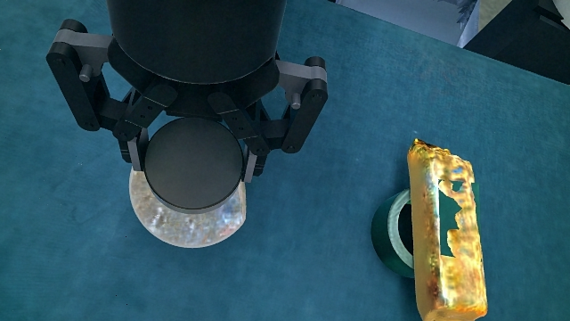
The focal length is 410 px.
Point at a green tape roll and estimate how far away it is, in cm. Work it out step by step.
Location: (392, 251)
Opposite edges: (389, 198), (393, 271)
Apparent size = √((393 − 389)² + (271 − 198)²) = 73 px
Actual size ≈ 8.3 cm
Distance from the camera = focal length × actual size ÷ apparent size = 410 × 8.3 ÷ 73 = 46.6 cm
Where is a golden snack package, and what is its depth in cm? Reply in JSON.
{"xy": [441, 299], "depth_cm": 37.3}
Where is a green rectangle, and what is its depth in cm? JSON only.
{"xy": [445, 207], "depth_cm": 40.0}
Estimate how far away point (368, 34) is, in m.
0.570
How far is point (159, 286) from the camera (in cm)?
41.1
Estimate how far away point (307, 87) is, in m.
0.210
